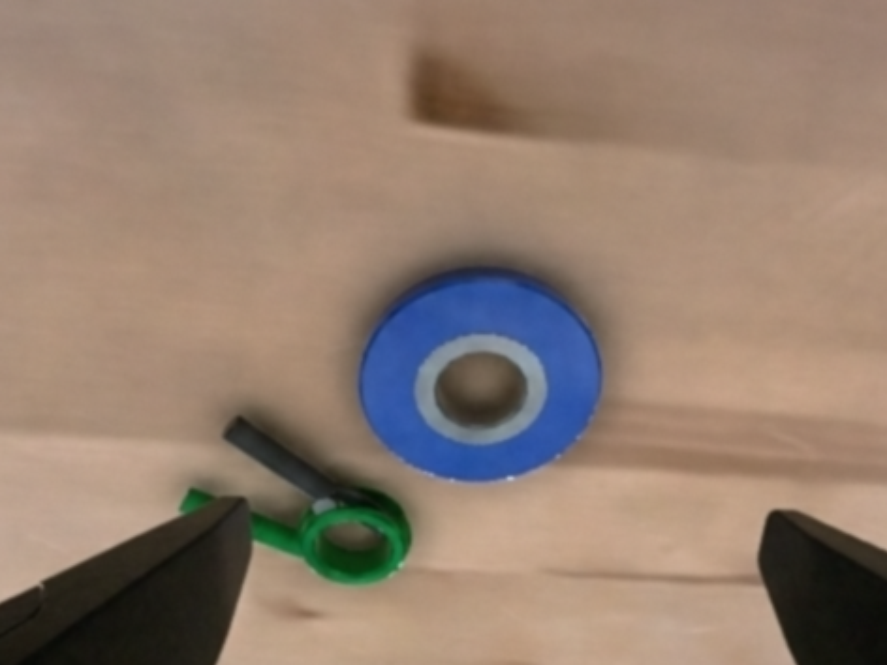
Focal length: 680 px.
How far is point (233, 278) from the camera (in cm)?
16.9
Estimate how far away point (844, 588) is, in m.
0.086
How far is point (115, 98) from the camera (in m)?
0.146
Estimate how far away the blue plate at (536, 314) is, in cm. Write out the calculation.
Real size ≈ 6.3 cm
Edge pixels: (358, 374), (601, 374)
Size in the image = 601 - 358 = 243 px
Depth = focal length * real size / size in the image = 680 * 6.3 / 243 = 17.6 cm
